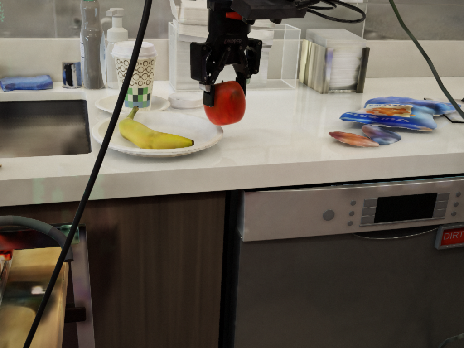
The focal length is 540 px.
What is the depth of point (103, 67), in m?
1.237
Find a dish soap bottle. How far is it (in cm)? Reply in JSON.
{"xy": [94, 42], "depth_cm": 120.0}
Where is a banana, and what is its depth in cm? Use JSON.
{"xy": [144, 138], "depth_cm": 86.5}
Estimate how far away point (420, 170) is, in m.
0.951
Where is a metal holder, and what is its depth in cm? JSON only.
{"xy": [318, 58], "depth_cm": 131.1}
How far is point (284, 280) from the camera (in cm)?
96.6
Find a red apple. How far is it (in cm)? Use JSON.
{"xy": [232, 113], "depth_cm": 89.3}
